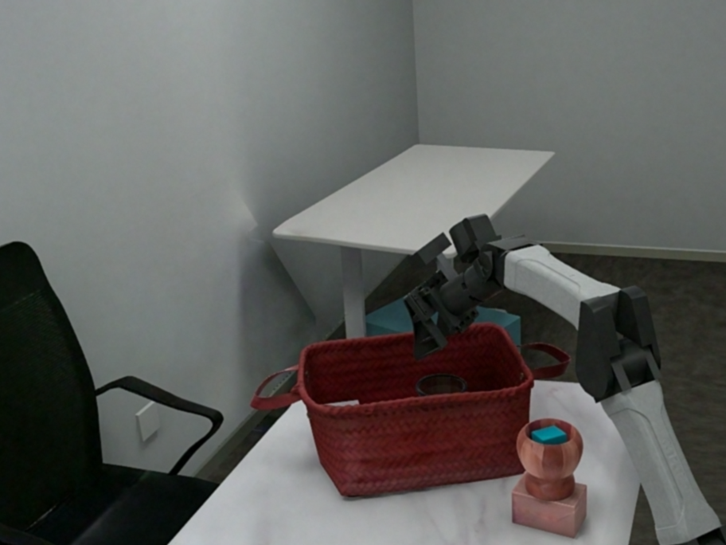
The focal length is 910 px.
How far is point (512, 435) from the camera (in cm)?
147.7
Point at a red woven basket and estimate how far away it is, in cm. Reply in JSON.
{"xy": [481, 429], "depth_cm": 145.8}
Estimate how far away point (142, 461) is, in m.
2.55
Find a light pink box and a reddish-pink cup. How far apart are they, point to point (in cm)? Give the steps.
Light pink box: pixel (555, 514), depth: about 134.4 cm
Reddish-pink cup: pixel (543, 465), depth: about 130.3 cm
Gap in the image plane: about 8.3 cm
Depth gap = 134.4 - 130.3 = 4.1 cm
Total distance = sqrt(gap in the image plane^2 + depth gap^2) = sqrt(8.3^2 + 4.1^2) = 9.3 cm
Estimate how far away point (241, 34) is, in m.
2.88
